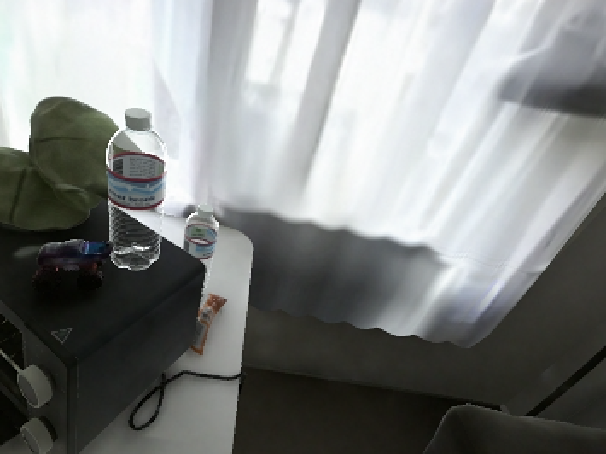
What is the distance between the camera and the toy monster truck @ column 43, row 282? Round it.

33 cm

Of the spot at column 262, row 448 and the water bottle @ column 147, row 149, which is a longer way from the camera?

the spot at column 262, row 448

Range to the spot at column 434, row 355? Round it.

142 cm

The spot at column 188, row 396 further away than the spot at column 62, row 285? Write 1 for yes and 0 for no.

1

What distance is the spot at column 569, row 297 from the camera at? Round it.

128 cm

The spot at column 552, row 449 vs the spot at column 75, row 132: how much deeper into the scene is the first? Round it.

35 cm

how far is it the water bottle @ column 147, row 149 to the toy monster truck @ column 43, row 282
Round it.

19 cm

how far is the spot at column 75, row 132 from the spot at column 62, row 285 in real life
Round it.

21 cm

